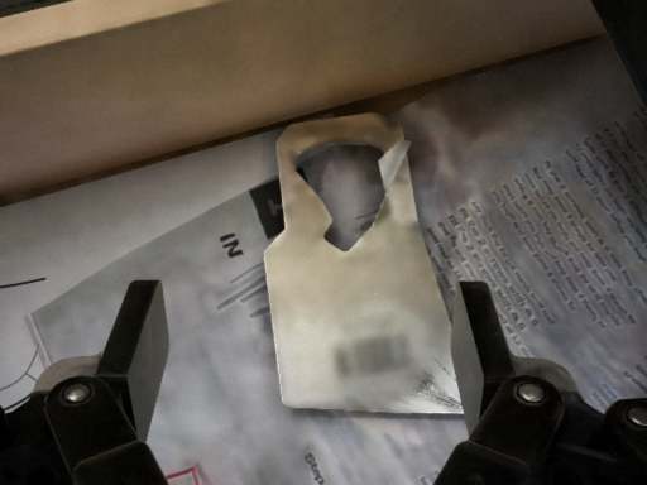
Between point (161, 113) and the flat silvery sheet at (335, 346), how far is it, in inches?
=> Looks like 3.7 inches.
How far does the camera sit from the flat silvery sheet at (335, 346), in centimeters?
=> The depth is 24.1 centimeters.
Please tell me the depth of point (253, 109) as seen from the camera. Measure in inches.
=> Point (253, 109) sits about 10.3 inches away.
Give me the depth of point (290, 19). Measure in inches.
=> I'd estimate 8.6 inches.
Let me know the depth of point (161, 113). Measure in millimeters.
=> Approximately 244 millimeters.
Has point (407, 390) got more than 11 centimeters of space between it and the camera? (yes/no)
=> yes
